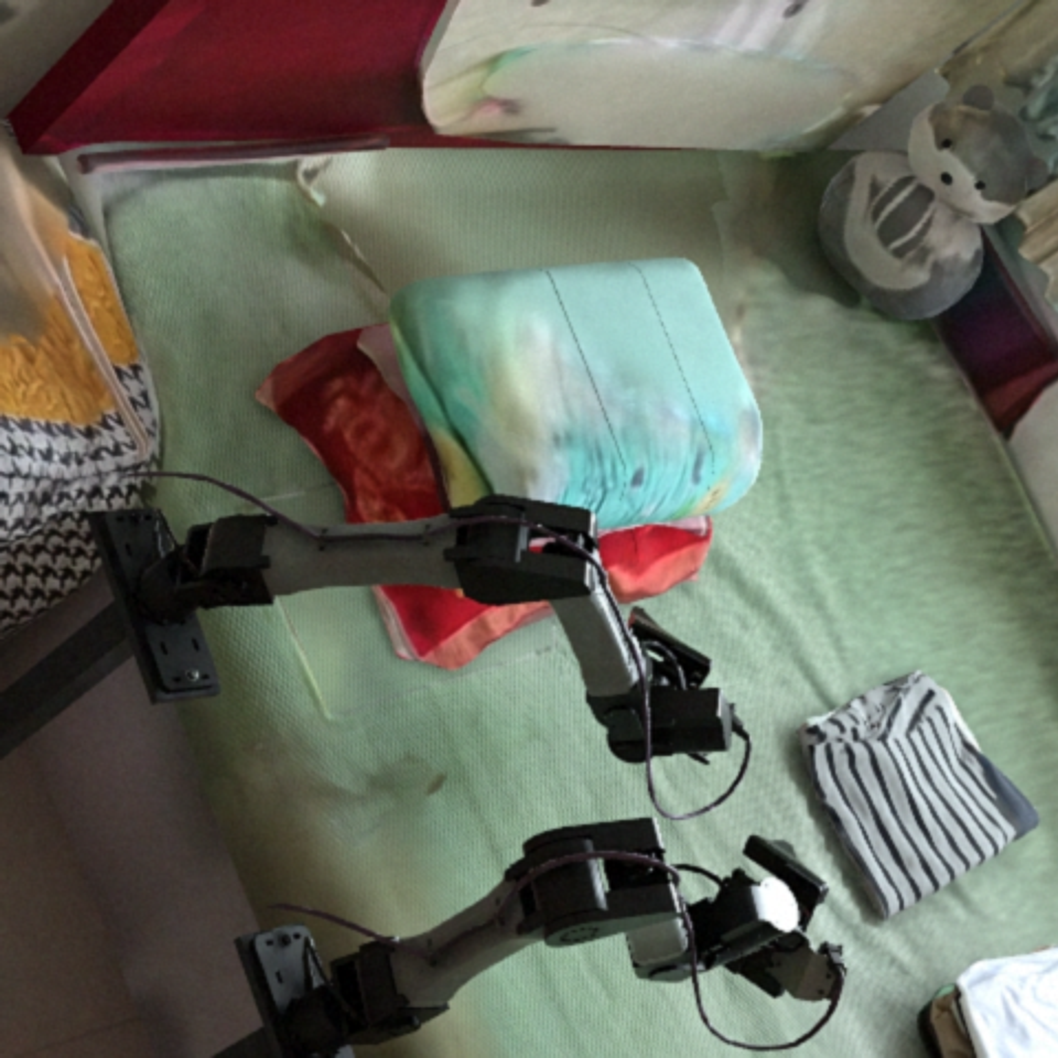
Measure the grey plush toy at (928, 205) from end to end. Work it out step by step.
True size ≈ 33.1 cm
Endpoints: (850, 284), (1016, 119)
Size in pixels = √((1016 − 850)² + (284 − 119)²) = 234 px
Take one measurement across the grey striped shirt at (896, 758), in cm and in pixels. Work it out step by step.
True size ≈ 26.4 cm
Endpoints: (860, 694), (963, 873)
Size in pixels = √((963 − 860)² + (873 − 694)²) = 207 px
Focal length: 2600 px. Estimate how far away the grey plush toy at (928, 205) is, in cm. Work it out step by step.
Distance from the camera = focal length × true size / size in pixels = 2600 × 33.1 / 234 = 367.8 cm
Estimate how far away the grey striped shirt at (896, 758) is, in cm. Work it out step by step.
Distance from the camera = focal length × true size / size in pixels = 2600 × 26.4 / 207 = 331.6 cm
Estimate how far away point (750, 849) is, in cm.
267.3
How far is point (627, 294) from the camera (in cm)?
298.6
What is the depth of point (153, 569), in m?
2.60
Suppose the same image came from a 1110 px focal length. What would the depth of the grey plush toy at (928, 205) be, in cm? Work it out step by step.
Distance from the camera = focal length × true size / size in pixels = 1110 × 33.1 / 234 = 157.0 cm
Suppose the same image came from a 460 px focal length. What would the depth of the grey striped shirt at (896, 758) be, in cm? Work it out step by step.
Distance from the camera = focal length × true size / size in pixels = 460 × 26.4 / 207 = 58.7 cm
